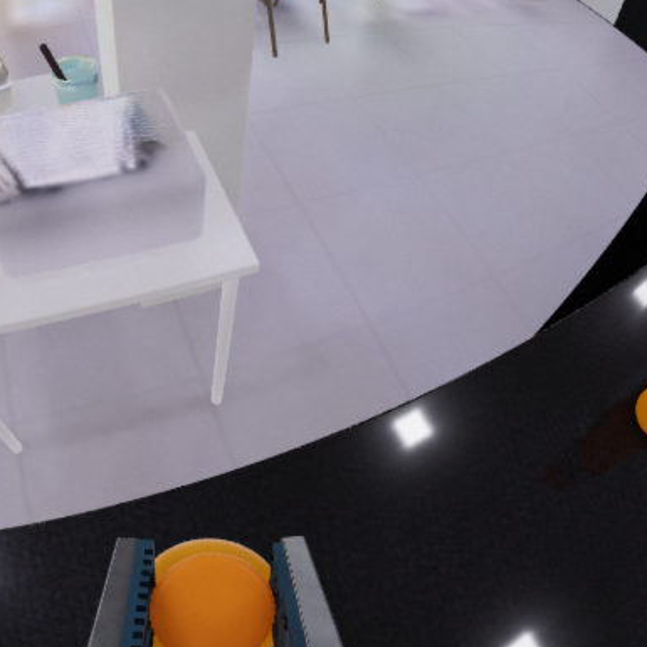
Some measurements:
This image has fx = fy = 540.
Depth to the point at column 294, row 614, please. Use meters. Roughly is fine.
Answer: 0.10
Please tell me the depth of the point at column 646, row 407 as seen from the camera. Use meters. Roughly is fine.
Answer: 0.40
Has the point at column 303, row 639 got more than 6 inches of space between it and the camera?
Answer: No
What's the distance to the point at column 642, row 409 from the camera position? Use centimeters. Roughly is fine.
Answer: 41
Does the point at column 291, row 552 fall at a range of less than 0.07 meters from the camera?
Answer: No
